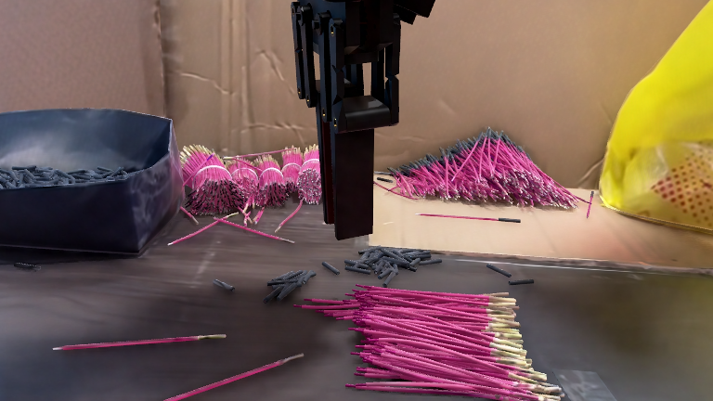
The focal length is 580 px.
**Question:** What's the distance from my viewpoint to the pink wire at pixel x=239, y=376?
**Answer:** Close to 305 mm.

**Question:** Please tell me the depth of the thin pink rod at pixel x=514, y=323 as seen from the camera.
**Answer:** Somewhere near 332 mm.

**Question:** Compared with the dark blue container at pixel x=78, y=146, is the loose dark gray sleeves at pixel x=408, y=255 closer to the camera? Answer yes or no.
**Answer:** Yes.

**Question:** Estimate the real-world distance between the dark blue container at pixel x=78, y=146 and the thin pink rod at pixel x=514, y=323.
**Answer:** 437 mm

